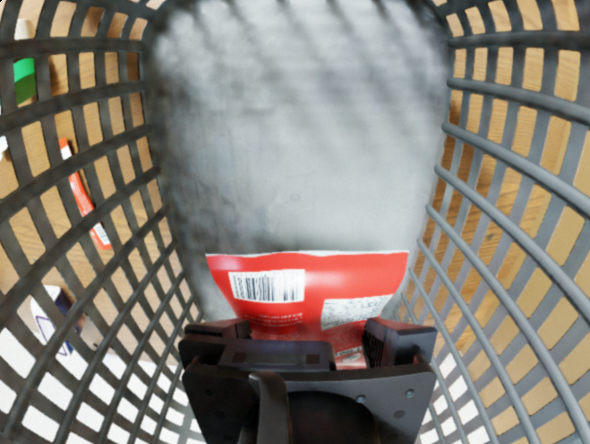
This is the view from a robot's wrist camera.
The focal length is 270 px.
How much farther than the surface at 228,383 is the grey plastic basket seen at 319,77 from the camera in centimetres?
9.1 cm
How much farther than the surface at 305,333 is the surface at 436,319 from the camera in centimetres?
3.6 cm
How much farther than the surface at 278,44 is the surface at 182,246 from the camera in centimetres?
8.4 cm
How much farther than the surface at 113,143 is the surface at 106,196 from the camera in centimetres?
11.7 cm
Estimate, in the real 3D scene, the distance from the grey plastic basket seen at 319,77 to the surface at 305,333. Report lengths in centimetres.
17.7 cm
